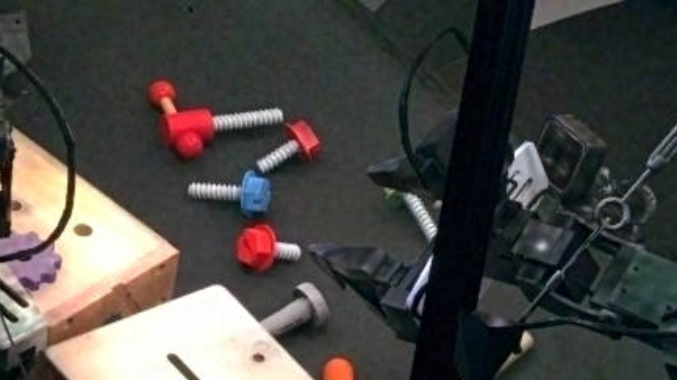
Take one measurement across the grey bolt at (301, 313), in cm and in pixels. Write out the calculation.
Actual size ≈ 3.9 cm
Edges: (283, 332), (321, 294)
Size in the image = √((321 - 283)² + (332 - 294)²) = 54 px
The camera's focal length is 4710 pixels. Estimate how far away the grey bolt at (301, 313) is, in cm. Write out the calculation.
Depth = focal length · actual size / size in the image = 4710 · 3.9 / 54 = 340.2 cm
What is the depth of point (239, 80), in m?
3.597
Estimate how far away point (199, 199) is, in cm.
348.9
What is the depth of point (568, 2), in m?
4.967
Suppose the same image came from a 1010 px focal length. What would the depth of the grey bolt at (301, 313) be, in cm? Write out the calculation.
Depth = focal length · actual size / size in the image = 1010 · 3.9 / 54 = 72.9 cm
